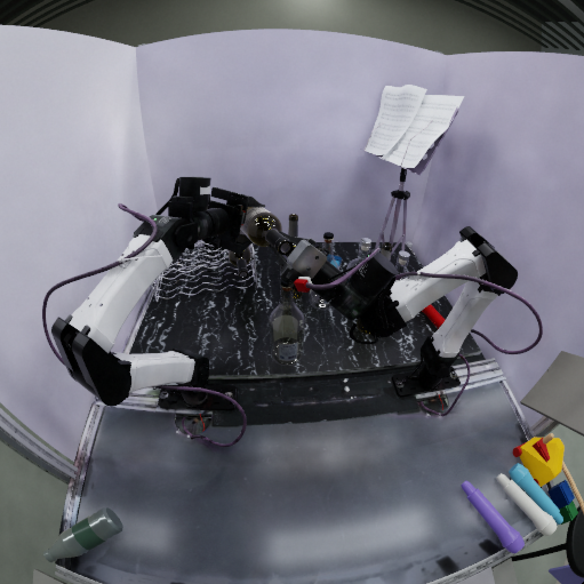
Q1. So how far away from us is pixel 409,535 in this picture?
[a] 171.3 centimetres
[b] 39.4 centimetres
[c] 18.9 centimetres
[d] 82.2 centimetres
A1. b

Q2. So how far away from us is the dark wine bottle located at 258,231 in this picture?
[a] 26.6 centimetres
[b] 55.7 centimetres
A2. b

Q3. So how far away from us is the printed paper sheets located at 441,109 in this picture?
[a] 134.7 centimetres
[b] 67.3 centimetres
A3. b

